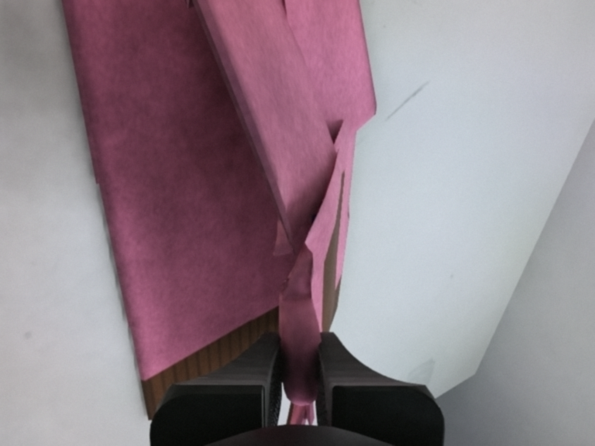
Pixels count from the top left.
Looking at this photo, what's the depth of pixel (19,207)? -> 194 mm.
Please compare pixel (1,93) and pixel (329,295) and say which is nearer to the camera. -> Pixel (1,93).
Distance, pixel (94,219) to pixel (329,295)? -> 102 mm.
